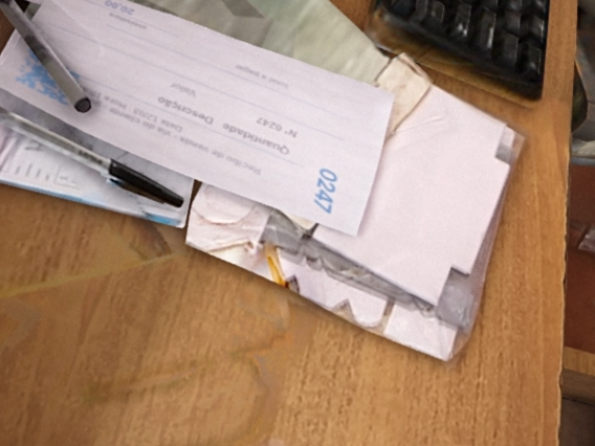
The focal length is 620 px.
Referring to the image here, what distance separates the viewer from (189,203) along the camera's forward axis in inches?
13.06

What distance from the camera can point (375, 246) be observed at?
13.26 inches

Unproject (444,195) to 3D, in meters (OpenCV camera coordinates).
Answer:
(0.086, -0.016, 0.358)

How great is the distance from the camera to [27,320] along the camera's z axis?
0.298 metres

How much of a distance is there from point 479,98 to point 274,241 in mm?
176

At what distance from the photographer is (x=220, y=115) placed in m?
0.340

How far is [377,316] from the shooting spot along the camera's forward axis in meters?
0.330

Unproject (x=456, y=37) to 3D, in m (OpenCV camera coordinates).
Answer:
(0.099, -0.115, 0.383)

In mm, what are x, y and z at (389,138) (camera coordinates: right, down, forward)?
(54, -50, 363)

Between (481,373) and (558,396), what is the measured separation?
0.049 m

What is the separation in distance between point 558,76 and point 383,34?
13.6 centimetres

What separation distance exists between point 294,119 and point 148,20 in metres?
0.099

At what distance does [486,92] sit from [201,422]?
0.272m

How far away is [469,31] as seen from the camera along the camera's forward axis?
39.1 cm

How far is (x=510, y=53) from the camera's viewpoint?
0.389 meters

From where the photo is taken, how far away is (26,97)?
1.031 feet

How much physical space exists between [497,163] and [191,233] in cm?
18.8

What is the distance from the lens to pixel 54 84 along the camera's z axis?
32.2 cm
